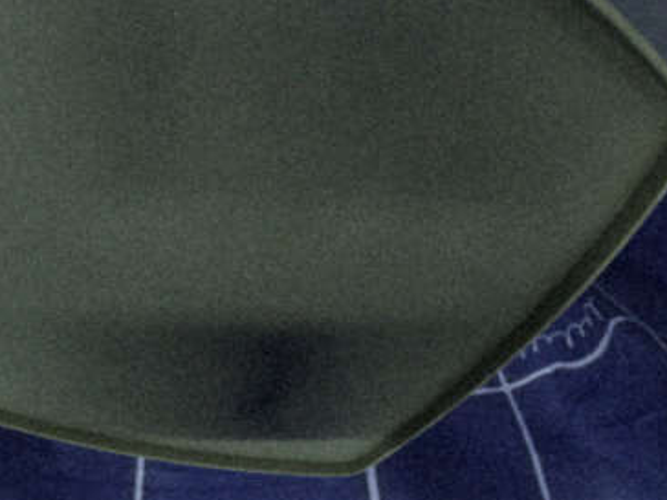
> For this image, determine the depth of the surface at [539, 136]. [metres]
0.075 m
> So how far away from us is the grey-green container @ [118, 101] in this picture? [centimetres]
6.0 cm
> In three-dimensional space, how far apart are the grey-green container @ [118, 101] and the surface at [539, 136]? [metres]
0.080 m
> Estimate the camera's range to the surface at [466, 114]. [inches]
2.8 in
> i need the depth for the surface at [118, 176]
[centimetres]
6.9 cm
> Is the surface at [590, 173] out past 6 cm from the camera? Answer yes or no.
yes
